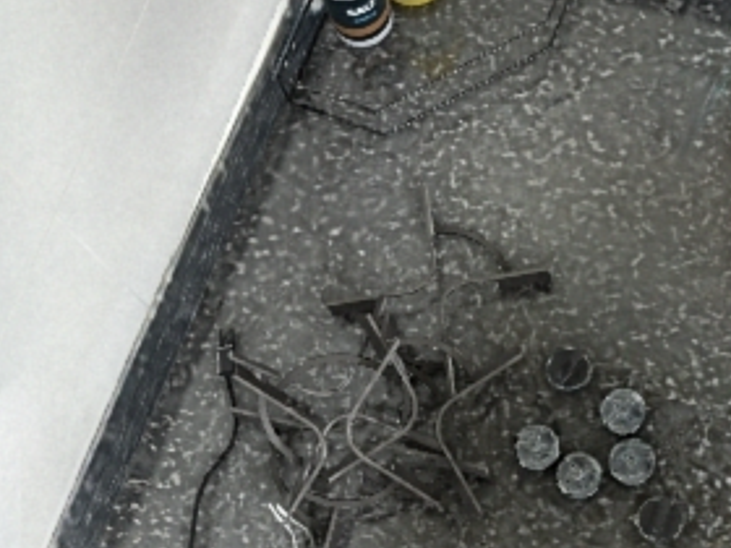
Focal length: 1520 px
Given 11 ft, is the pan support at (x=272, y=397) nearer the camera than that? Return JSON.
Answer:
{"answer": true}
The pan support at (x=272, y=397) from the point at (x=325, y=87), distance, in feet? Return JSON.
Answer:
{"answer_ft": 1.2}
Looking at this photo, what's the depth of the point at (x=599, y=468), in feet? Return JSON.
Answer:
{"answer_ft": 4.6}
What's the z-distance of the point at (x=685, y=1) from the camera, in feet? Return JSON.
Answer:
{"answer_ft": 5.1}
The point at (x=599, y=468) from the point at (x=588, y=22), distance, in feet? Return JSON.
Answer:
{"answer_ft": 1.5}
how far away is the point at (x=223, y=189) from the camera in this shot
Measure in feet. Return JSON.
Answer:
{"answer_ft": 4.9}
